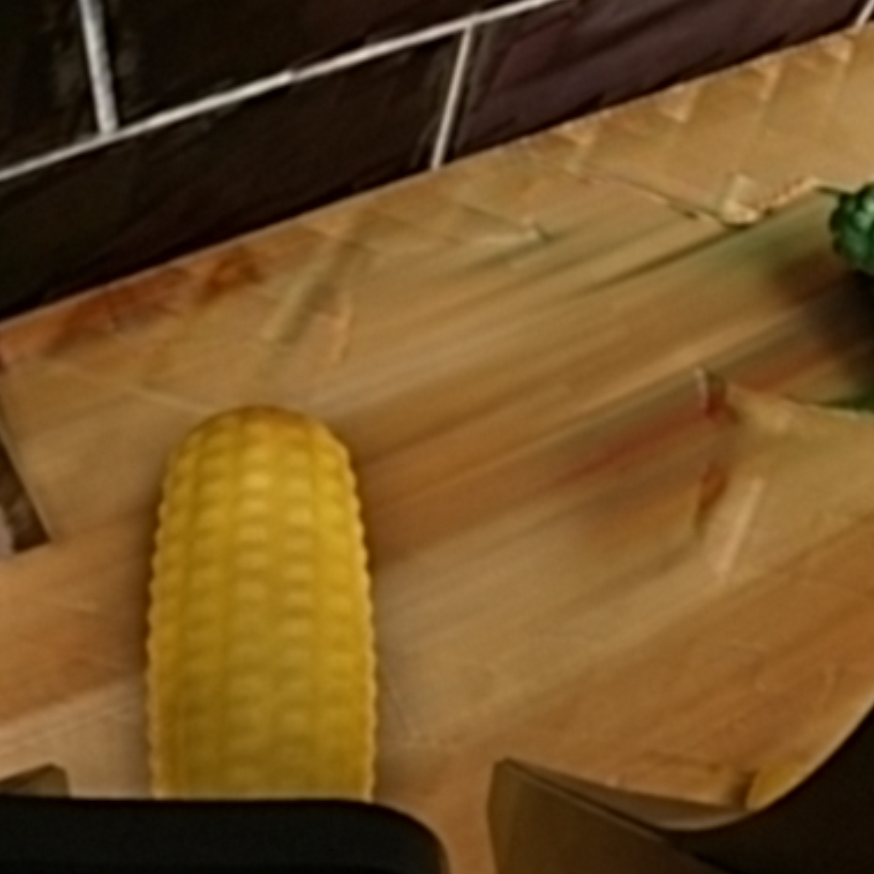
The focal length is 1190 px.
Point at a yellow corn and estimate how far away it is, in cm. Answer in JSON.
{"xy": [291, 716], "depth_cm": 16.5}
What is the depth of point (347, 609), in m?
0.177
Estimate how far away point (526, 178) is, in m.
0.248
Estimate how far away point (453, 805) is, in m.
0.188
